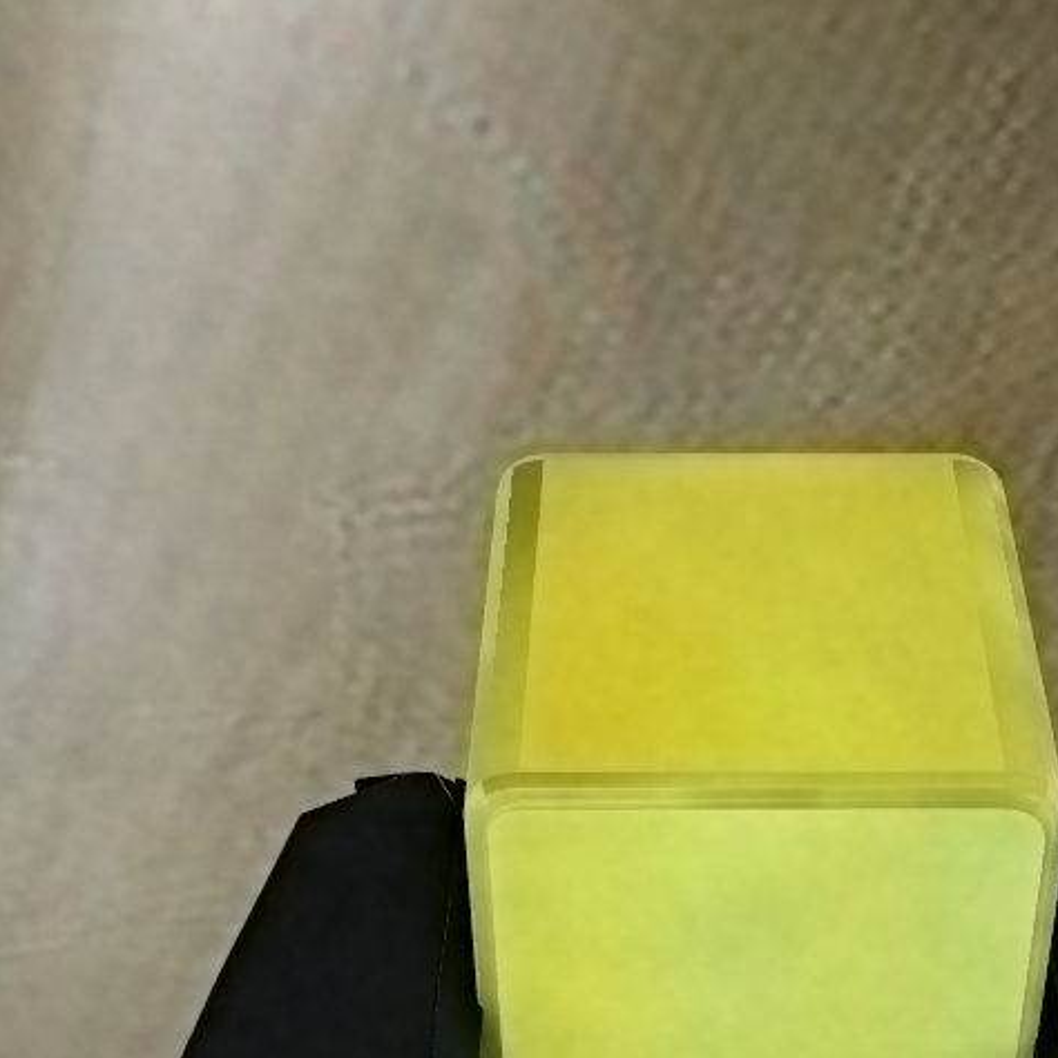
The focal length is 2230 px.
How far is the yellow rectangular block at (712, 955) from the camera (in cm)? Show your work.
Real size ≈ 2.9 cm
Opposite edges: (473, 955), (1048, 955)
Size in the image = 1048 − 473 = 575 px
Depth = focal length × real size / size in the image = 2230 × 2.9 / 575 = 11.2 cm
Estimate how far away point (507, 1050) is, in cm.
11.7
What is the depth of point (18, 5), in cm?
18.3
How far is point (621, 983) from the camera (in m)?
0.114
